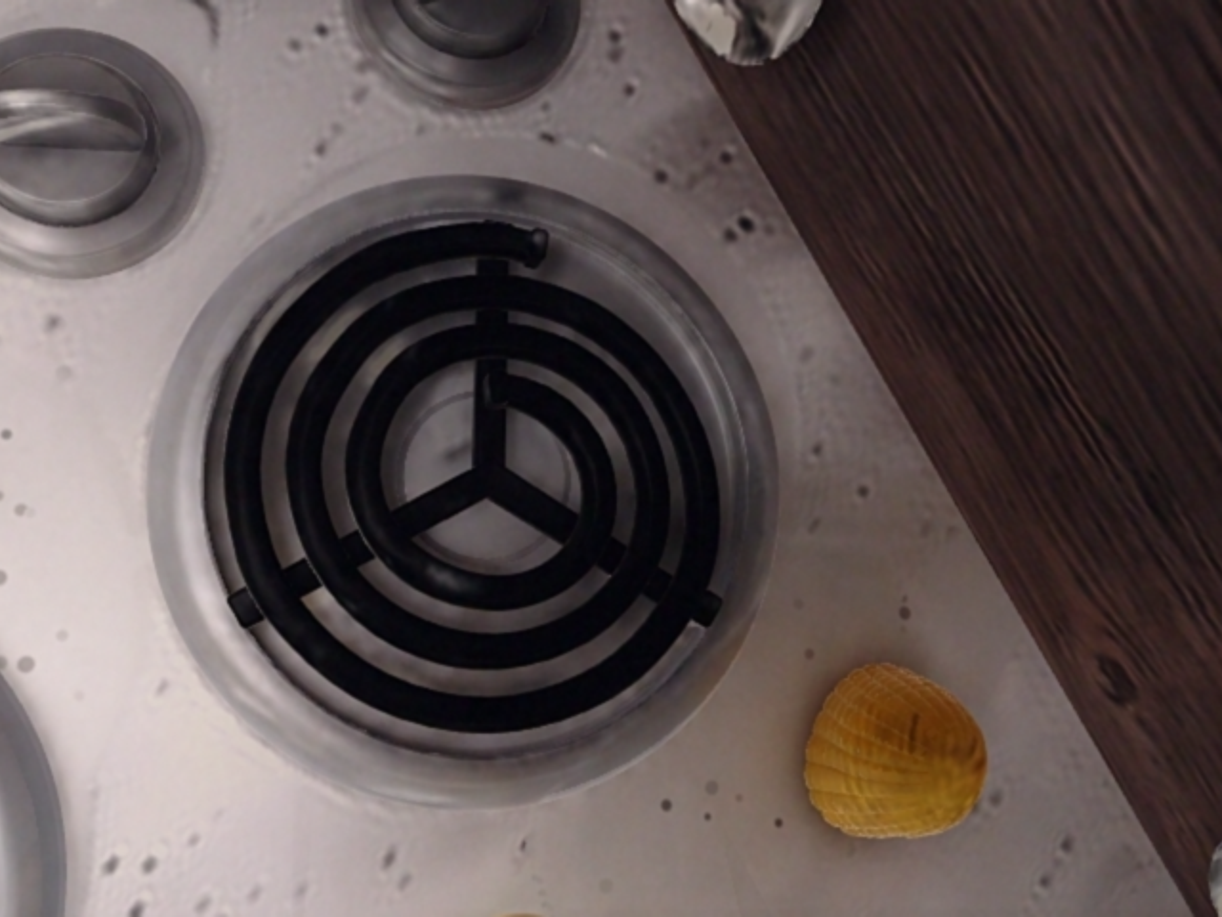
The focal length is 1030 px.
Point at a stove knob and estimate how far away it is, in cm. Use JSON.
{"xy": [86, 136], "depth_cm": 19.9}
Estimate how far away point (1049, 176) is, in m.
0.179
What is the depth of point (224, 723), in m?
0.201
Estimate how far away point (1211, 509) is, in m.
0.182
